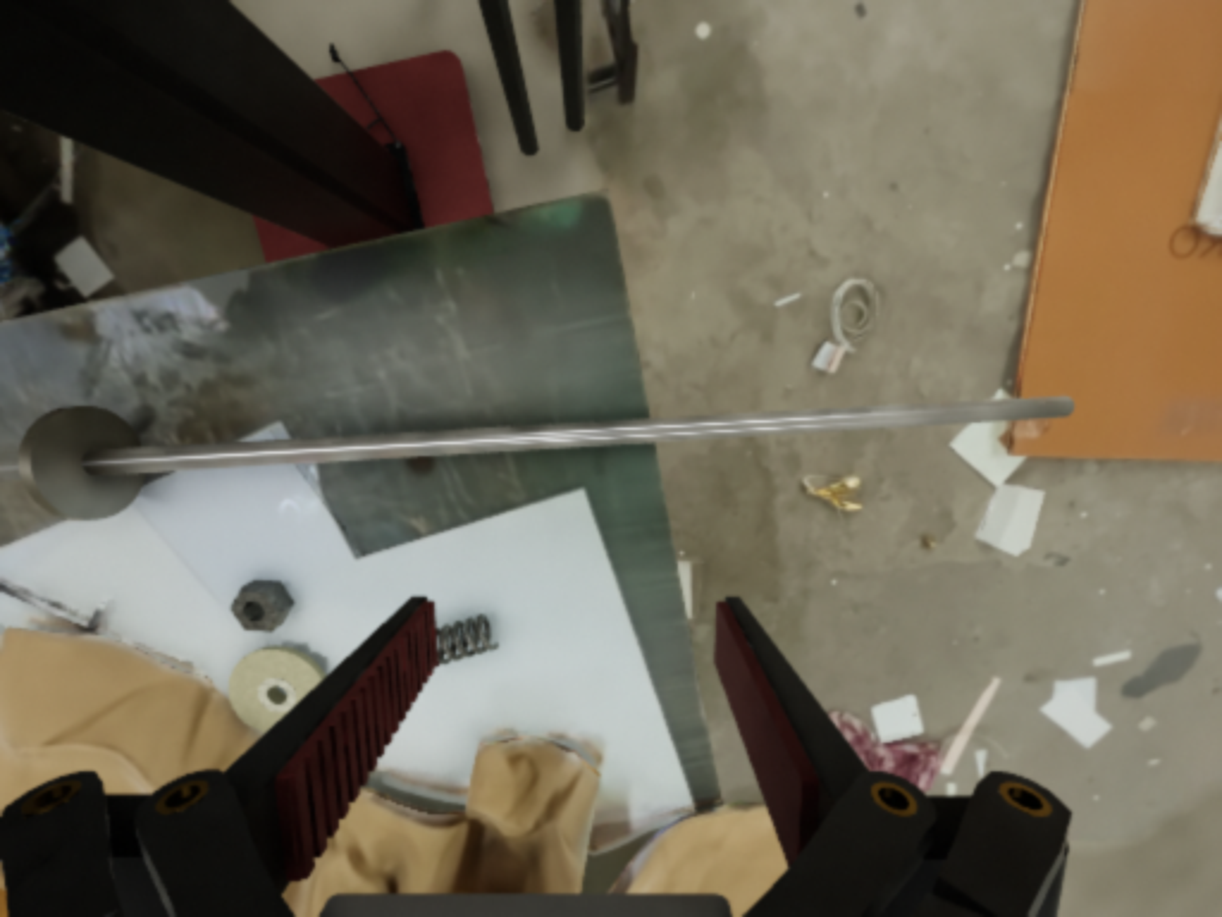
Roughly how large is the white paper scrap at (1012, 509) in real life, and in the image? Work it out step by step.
True span ≈ 13.9 cm
Edges: (1002, 548), (1019, 487)
Span in the image = sqrt((1019 - 1002)^2 + (548 - 487)^2) = 63 px
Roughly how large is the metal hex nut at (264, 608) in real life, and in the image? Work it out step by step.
True span ≈ 3.5 cm
Edges: (247, 582), (277, 628)
Span in the image = sqrt((277 - 247)^2 + (628 - 582)^2) = 55 px
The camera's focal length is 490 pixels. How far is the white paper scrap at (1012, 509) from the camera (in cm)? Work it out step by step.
Depth = focal length * true span / span in the image = 490 * 13.9 / 63 = 108.1 cm
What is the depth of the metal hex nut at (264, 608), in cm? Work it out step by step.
Depth = focal length * true span / span in the image = 490 * 3.5 / 55 = 31.2 cm
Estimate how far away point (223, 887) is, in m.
0.060
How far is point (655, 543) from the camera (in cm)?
32.1
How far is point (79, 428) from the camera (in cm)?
27.7
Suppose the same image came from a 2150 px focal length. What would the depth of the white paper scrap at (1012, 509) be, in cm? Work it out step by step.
Depth = focal length * true span / span in the image = 2150 * 13.9 / 63 = 474.4 cm
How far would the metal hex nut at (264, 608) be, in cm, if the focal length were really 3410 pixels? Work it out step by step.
Depth = focal length * true span / span in the image = 3410 * 3.5 / 55 = 217.0 cm
